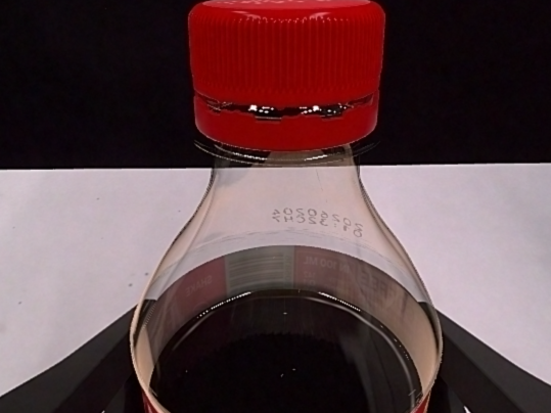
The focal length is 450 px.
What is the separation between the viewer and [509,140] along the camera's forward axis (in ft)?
4.496

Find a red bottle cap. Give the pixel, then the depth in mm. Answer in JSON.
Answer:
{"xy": [266, 70], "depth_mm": 58}

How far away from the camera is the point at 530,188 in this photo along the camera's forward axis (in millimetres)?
306

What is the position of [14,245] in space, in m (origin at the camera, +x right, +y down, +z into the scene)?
(-0.151, 0.022, 0.262)

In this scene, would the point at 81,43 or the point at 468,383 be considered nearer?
the point at 468,383

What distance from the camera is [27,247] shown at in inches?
10.28

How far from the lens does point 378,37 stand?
2.48 inches

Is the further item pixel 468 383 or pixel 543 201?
pixel 543 201

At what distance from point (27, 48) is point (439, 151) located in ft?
3.766

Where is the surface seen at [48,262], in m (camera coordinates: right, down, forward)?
(-0.126, 0.031, 0.253)

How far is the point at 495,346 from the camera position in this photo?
0.213 metres

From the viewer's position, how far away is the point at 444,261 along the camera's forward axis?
25.4cm

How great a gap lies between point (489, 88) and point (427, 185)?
111.2 cm

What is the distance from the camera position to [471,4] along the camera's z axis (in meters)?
1.100

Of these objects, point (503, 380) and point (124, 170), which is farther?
point (124, 170)

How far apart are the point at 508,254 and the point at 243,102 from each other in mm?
243

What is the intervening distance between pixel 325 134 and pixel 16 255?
250mm

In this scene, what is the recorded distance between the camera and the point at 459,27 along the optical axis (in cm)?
113.6
